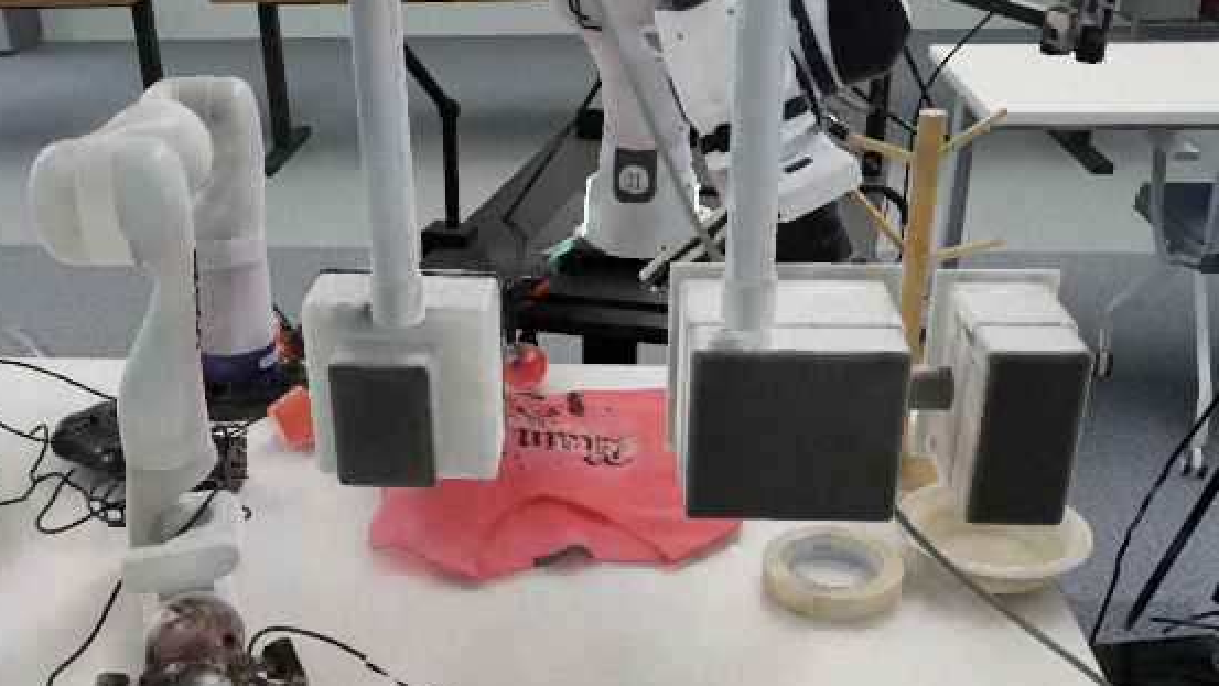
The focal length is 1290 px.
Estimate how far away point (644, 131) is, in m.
1.62
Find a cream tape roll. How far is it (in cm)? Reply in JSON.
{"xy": [840, 539], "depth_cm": 112.1}
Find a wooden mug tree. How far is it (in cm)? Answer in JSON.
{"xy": [924, 148], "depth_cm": 112.4}
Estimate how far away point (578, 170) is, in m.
2.19
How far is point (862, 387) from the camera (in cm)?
63.2
